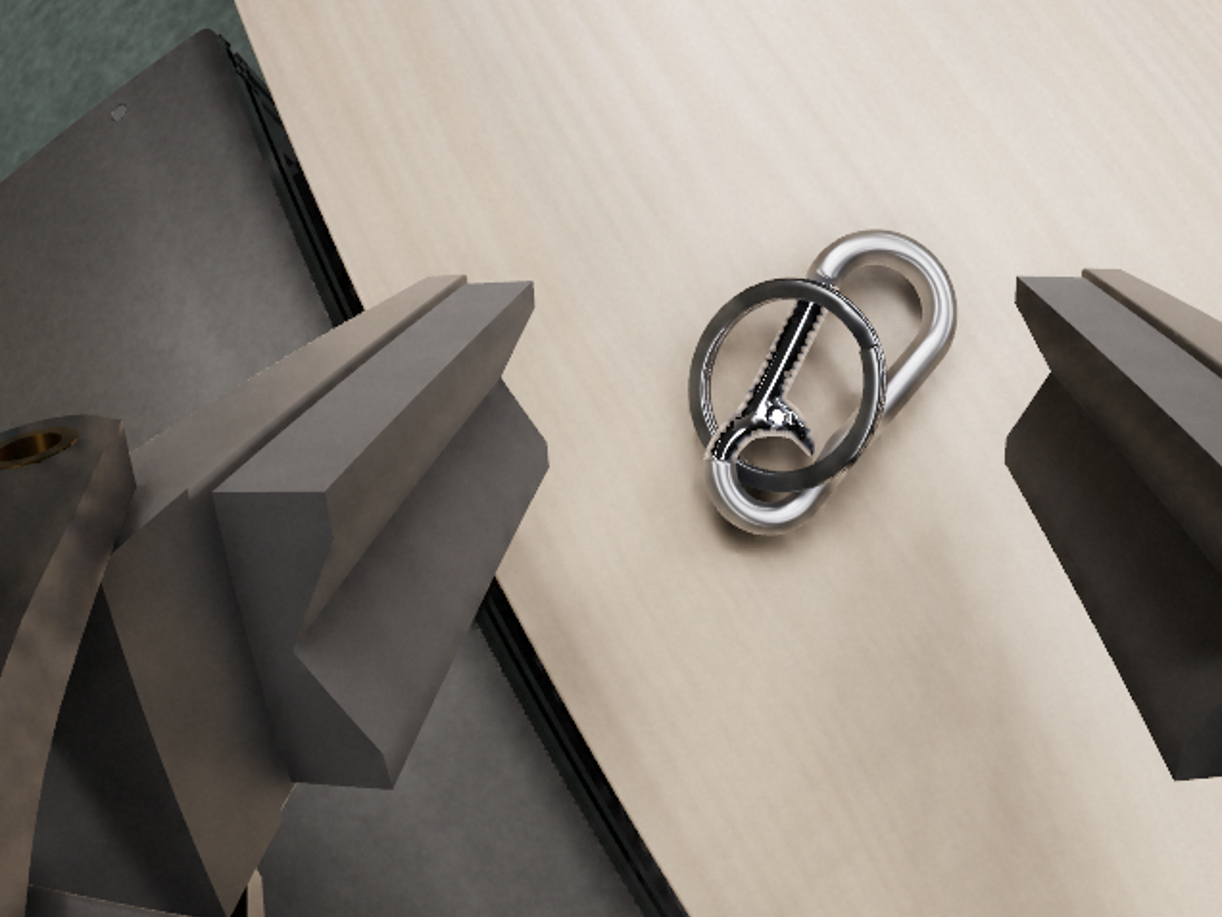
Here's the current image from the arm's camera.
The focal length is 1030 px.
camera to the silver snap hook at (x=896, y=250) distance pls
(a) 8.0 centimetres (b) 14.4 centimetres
b
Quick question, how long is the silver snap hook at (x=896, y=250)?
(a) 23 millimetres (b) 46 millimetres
b
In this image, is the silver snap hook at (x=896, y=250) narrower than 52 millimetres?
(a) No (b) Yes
b
